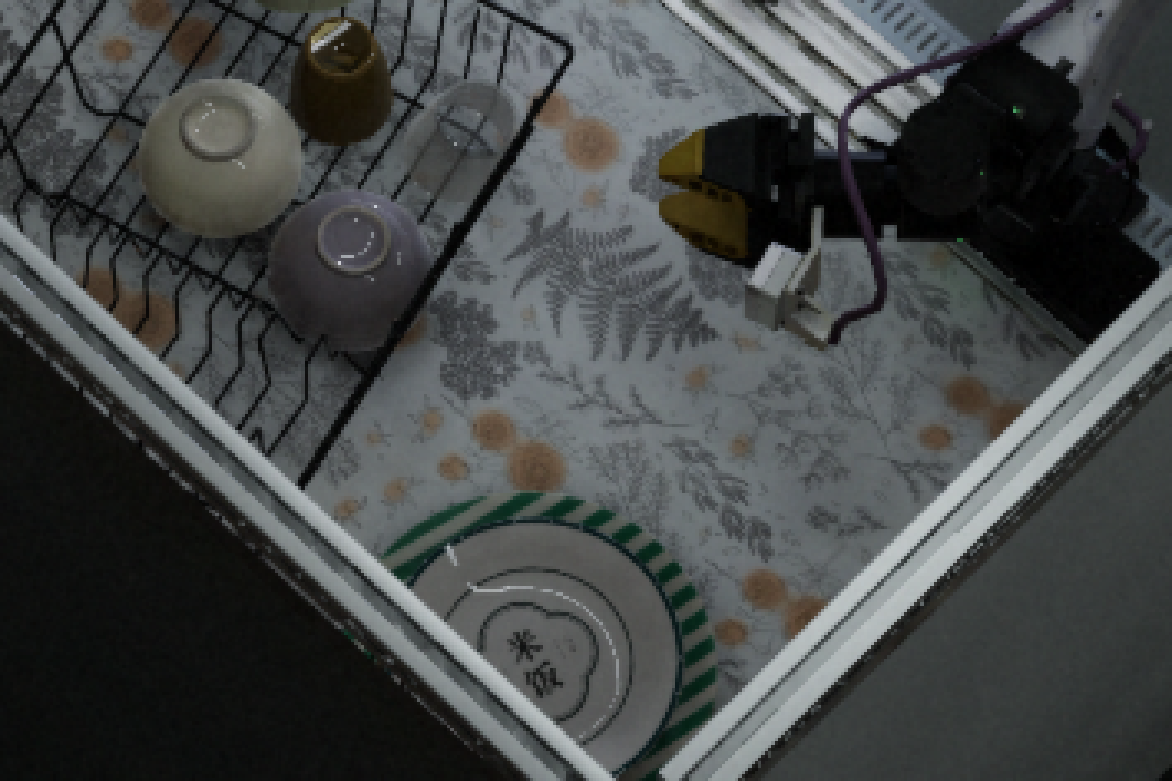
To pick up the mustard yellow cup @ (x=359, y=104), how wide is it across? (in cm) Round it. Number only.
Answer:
7
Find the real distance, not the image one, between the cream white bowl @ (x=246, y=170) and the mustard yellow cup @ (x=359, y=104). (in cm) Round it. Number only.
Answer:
9
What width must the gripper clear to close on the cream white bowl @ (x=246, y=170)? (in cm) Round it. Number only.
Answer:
11
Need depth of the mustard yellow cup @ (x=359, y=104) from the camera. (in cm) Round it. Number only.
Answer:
355
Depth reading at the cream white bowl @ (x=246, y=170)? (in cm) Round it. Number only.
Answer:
353
